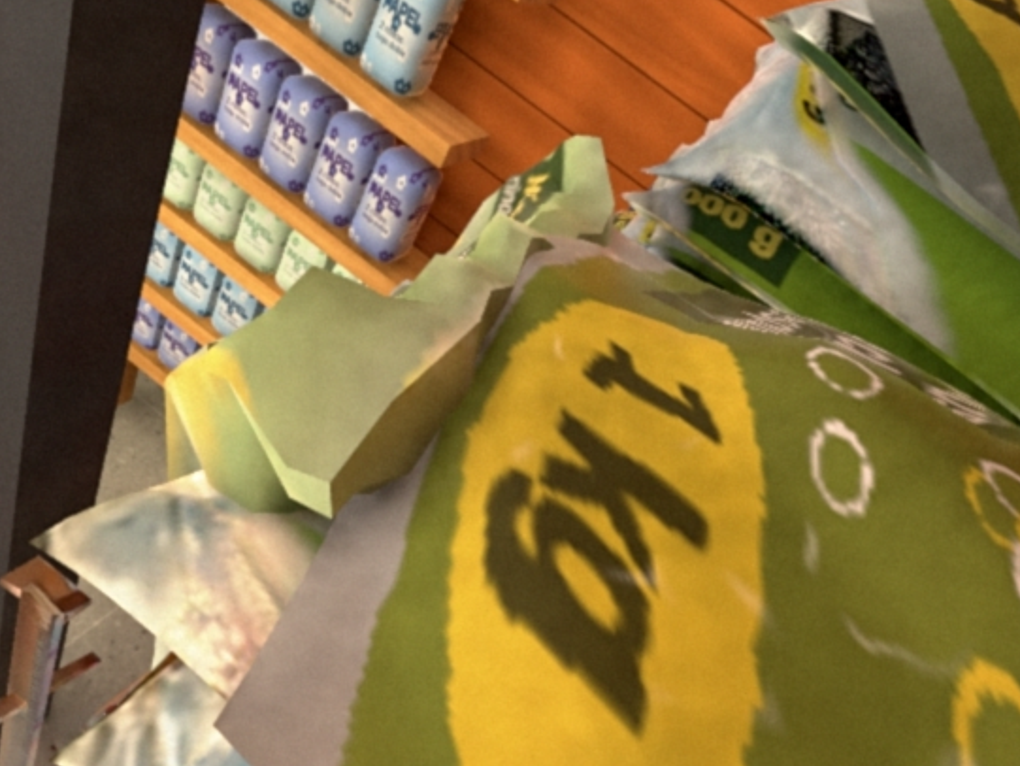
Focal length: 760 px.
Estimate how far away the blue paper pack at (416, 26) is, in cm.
124.6
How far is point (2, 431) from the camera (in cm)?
90.0
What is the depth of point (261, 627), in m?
0.097
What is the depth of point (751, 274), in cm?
22.1
